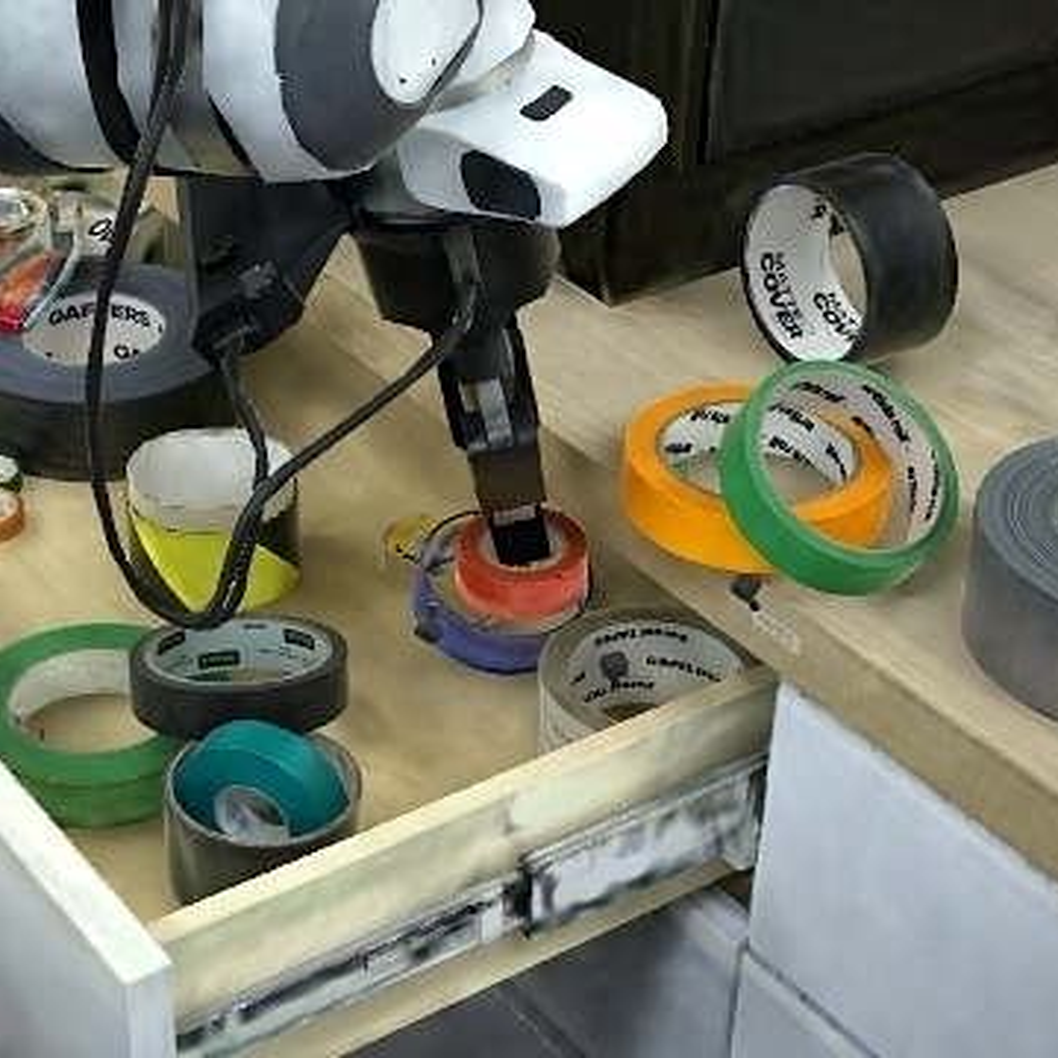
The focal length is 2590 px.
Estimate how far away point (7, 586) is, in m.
1.262
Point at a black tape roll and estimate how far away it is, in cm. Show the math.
Location: (912, 224)
Opposite edges: (821, 164), (875, 362)
Span in pixels = sqrt((875 - 821)**2 + (362 - 164)**2) = 205 px
Real span ~ 8.7 cm
Distance = focal length * real span / span in pixels = 2590 * 8.7 / 205 = 109.9 cm
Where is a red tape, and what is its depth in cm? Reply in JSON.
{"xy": [474, 542], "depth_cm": 104.7}
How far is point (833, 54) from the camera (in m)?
1.176
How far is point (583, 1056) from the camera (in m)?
1.230
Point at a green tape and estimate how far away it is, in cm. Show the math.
Location: (903, 448)
Opposite edges: (752, 393), (922, 564)
Span in pixels = sqrt((922 - 752)**2 + (564 - 393)**2) = 241 px
Real span ~ 9.0 cm
Distance = focal length * real span / span in pixels = 2590 * 9.0 / 241 = 96.7 cm
